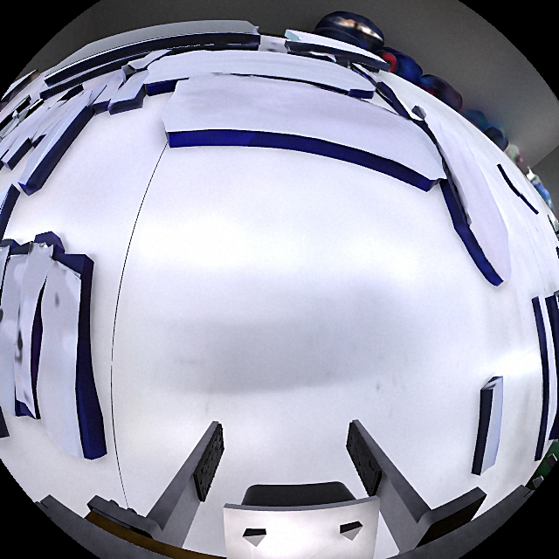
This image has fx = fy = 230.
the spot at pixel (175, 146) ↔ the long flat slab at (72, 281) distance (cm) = 22.8
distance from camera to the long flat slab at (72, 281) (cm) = 16.3
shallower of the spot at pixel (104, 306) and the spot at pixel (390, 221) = spot at pixel (104, 306)
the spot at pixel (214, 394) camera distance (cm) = 18.6
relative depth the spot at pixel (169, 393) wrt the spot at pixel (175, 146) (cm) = -9.1
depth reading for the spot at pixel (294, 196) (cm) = 27.7
